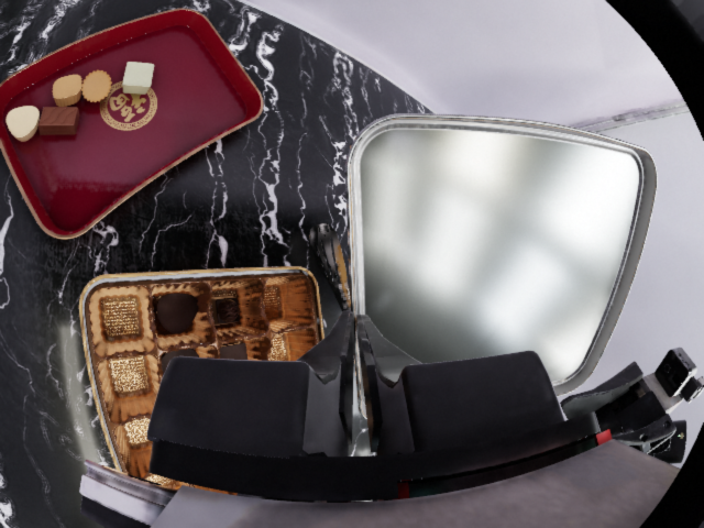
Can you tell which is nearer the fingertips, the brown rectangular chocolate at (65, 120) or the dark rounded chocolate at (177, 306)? The dark rounded chocolate.
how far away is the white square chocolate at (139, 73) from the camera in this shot ~18.4 cm.
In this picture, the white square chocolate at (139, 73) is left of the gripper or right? Left.
